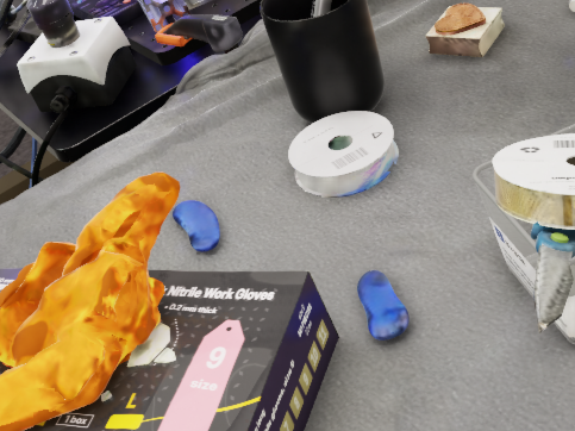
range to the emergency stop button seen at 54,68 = 86.5cm
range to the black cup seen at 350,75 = 70.7cm
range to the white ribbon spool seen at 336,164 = 67.2cm
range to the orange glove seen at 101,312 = 50.0cm
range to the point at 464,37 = 76.1cm
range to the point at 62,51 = 86.5cm
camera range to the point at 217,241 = 66.7cm
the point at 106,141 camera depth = 85.8cm
